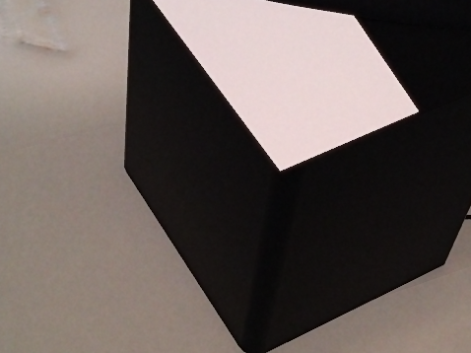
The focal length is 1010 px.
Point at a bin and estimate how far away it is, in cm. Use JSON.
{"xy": [255, 191], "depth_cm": 131.7}
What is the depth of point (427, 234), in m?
1.601
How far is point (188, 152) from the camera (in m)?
1.479
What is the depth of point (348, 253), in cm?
148.9
